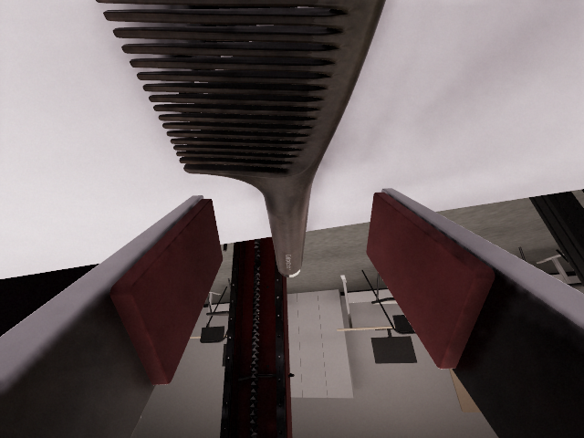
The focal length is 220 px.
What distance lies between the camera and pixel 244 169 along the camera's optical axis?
0.245ft

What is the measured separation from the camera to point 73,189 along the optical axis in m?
0.096

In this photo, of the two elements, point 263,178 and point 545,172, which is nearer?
point 263,178

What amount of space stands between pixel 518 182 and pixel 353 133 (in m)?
0.092

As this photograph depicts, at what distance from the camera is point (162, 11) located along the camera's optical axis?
0.040 m

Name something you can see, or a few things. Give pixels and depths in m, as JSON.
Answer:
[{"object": "dark brown comb", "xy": [285, 140], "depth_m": 0.066}]

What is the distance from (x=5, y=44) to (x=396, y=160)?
113mm

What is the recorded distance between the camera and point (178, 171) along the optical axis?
0.089 metres

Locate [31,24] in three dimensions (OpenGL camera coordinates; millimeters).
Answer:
(-54, 41, -46)

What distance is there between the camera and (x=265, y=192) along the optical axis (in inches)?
3.20

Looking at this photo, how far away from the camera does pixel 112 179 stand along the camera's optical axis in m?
0.092

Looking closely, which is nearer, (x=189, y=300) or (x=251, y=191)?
(x=189, y=300)

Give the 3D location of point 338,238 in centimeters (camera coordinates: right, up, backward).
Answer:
(40.5, -17.2, -194.5)

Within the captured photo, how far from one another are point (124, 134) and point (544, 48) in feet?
0.389

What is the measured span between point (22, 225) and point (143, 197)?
3.28 inches

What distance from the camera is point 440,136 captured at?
7.8 centimetres

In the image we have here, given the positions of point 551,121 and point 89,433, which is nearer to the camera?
point 89,433

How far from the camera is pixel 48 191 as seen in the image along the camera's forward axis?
0.317ft
